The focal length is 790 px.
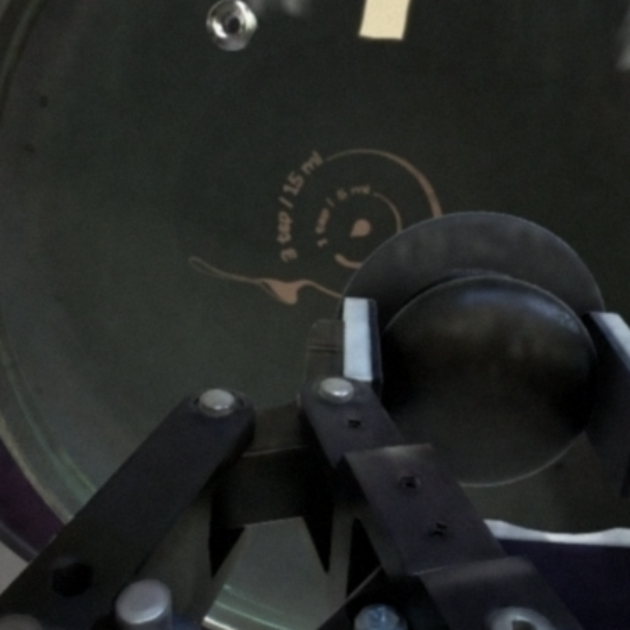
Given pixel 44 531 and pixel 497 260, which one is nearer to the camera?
pixel 497 260

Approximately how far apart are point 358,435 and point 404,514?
23mm

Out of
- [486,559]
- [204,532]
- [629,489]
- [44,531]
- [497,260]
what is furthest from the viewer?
[44,531]

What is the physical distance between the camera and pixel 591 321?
16.0 cm

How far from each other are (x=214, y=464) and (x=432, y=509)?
3.1 cm

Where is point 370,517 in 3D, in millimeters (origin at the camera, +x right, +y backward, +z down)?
(7, -93, 24)

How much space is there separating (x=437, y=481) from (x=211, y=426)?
0.035 meters

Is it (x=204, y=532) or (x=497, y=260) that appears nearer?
(x=204, y=532)

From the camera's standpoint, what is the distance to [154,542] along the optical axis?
0.302 feet

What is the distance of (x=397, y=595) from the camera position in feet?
0.281

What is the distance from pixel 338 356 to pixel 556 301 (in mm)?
42

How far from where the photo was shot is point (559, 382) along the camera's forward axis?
0.480ft

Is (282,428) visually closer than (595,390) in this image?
Yes

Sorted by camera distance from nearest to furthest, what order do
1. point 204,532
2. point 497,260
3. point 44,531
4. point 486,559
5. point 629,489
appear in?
1. point 486,559
2. point 204,532
3. point 629,489
4. point 497,260
5. point 44,531

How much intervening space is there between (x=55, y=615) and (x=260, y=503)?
0.044 m

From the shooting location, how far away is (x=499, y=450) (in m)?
0.152

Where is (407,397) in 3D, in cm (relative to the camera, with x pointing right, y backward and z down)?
(1.8, -14.9, 1.6)

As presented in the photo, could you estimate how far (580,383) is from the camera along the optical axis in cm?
14.8

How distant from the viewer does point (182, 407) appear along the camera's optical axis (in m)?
0.118

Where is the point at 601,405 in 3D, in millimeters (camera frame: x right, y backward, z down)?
(56, -152, 18)

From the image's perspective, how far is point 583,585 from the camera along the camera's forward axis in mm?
91

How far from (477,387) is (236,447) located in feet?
0.173

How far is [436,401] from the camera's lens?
5.82 inches
